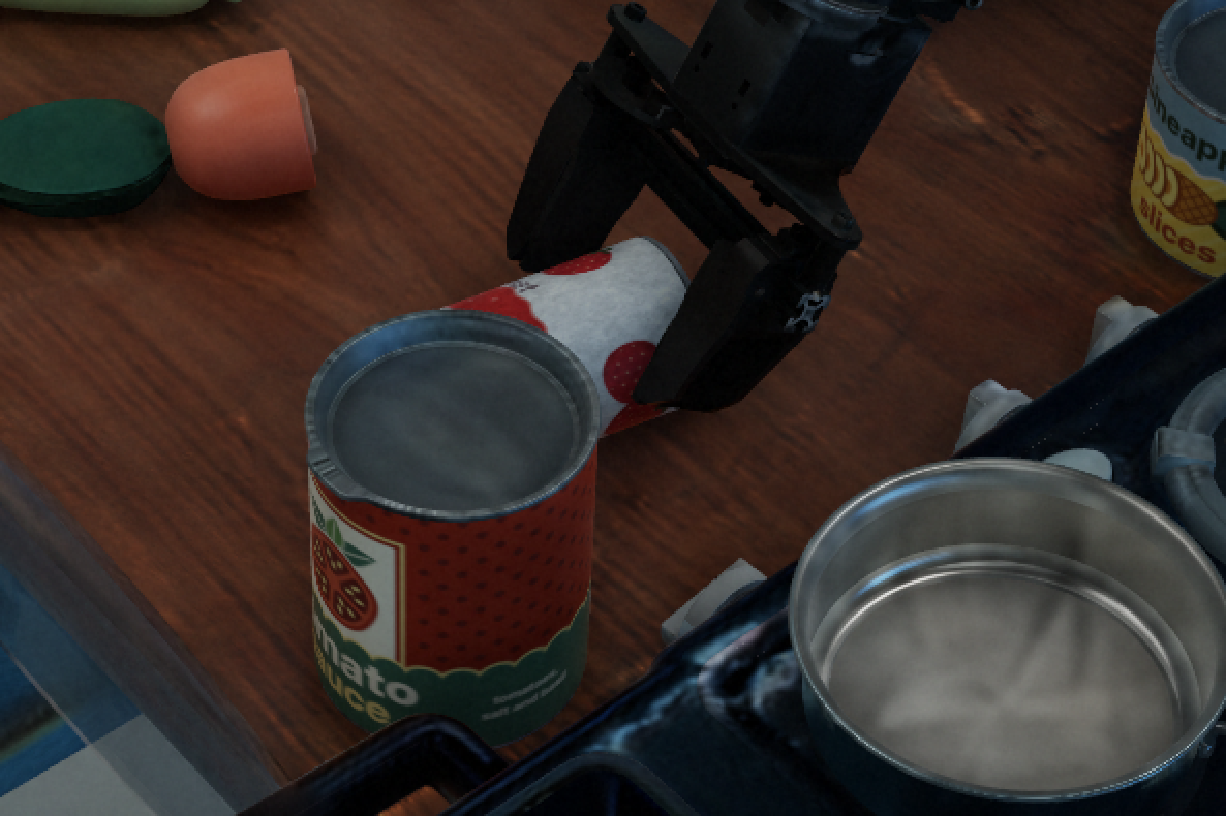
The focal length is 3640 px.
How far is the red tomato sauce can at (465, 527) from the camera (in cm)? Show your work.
Actual size ≈ 6.4 cm
Endpoints: (310, 519), (593, 535)
Size in pixels = √((593 - 310)² + (535 - 519)²) = 283 px
Distance = focal length · actual size / size in pixels = 3640 · 6.4 / 283 = 82.3 cm
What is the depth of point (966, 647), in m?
0.82
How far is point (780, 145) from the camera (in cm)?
88.8
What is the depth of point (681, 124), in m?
0.90
